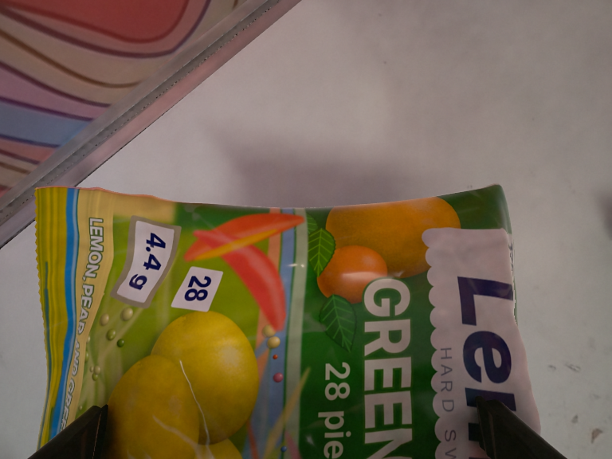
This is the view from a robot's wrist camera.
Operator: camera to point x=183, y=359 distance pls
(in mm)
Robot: 72
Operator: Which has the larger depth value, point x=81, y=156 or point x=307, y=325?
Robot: point x=81, y=156
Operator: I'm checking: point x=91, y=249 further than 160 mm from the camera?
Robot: No
